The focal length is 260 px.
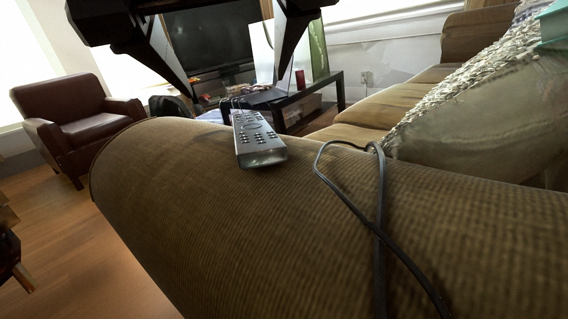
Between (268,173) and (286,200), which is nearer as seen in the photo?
(286,200)

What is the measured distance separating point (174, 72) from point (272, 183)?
12.5 cm

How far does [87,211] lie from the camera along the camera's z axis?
5.579 feet

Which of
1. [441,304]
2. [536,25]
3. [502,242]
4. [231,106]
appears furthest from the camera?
[231,106]

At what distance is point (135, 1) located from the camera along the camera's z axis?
7.20 inches

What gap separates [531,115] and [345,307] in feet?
0.741

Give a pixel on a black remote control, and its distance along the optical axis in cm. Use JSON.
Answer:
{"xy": [250, 134], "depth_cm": 26.5}

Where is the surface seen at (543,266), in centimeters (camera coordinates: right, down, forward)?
(11.2, 4.6, 11.0)

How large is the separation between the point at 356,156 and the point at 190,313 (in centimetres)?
19.6

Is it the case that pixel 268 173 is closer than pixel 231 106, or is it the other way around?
pixel 268 173

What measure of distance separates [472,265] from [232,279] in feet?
0.459

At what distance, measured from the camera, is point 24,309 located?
1.062 metres

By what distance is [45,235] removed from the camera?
1523mm

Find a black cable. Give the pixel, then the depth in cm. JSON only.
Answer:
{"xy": [416, 271], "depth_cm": 10.4}

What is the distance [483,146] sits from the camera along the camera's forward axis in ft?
0.710

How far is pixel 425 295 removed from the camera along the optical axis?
11.9cm

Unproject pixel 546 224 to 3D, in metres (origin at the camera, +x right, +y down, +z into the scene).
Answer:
(0.129, 0.032, 0.126)

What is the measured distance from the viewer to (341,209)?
0.170 meters

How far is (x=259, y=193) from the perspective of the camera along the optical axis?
209mm
